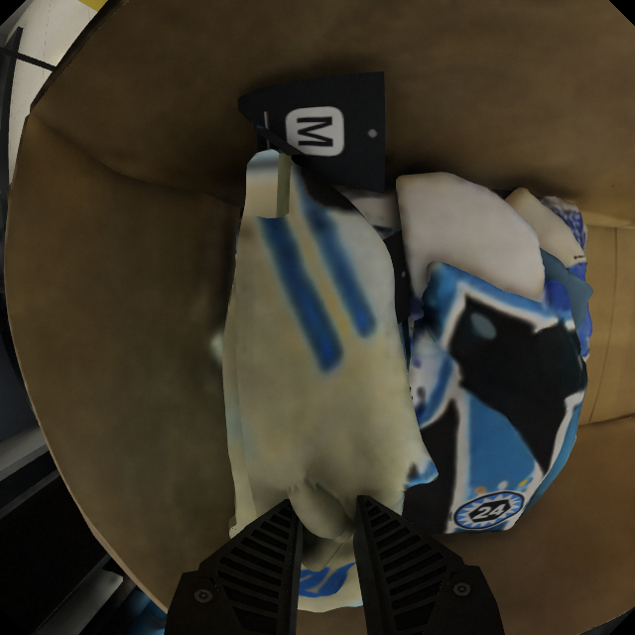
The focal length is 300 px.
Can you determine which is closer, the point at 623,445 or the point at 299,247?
the point at 299,247

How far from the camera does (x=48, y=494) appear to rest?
0.833 feet

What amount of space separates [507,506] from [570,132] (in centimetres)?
28.4

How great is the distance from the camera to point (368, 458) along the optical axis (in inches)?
4.19

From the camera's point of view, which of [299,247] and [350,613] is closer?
[299,247]

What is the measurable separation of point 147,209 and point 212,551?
0.738 ft

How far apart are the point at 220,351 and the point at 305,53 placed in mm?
190

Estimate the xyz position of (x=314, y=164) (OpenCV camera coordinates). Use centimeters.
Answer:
(-0.1, -6.0, 10.6)

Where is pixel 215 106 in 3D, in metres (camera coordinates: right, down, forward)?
(-0.038, -0.078, 0.086)

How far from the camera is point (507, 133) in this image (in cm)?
14.8

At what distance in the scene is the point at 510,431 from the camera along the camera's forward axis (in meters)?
0.163

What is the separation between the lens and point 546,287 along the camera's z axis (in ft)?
0.551

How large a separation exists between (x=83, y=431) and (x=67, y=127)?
0.115 m

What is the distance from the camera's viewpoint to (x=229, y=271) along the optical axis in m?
0.223

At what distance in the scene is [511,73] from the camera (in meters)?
0.079

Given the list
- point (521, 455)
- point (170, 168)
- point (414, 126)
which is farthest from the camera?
point (521, 455)

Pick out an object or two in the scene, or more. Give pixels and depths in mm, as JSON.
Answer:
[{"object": "folded jersey", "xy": [447, 212], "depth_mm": 172}]

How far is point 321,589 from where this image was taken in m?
0.094
